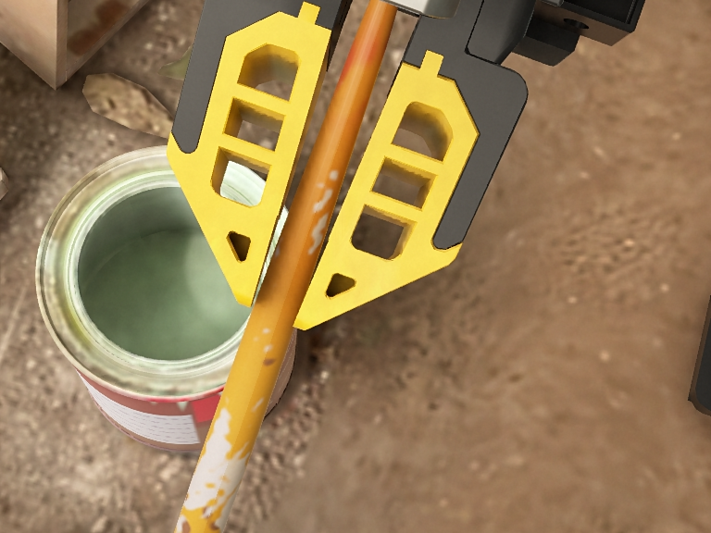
- quick q: the flat brown leaf @ (133, 109) under 170 centimetres from the cam?
- yes
- how far away is the paintbrush @ (280, 309) from the camera in this shot
A rough figure will do. Answer in a sentence.
- It's roughly 30 centimetres from the lens.
- checking depth order, the spot at pixel (361, 194) or the spot at pixel (196, 272) nearer the camera? Answer in a sentence.
- Pretty sure it's the spot at pixel (361, 194).
- Compute the depth of the spot at pixel (242, 33) in camera coordinates. A rough figure will do. Tell me briefly.
- Around 27 centimetres.
- What's the spatial distance between the flat brown leaf @ (133, 109) and the paintbrush @ (280, 309)? A rough figure will do. Answer in a sentence.
- That's roughly 52 centimetres.
- Depth of the spot at pixel (282, 277) from the viewer? A rough figure will do. Tell me briefly.
- Roughly 30 centimetres.
- From the camera, how far is the spot at pixel (205, 119)? A rough figure will do. Tell me briefly.
- About 28 centimetres from the camera.
- depth from camera for the spot at pixel (210, 153)
A rough figure will do. Tell me briefly.
- Maybe 28 centimetres.
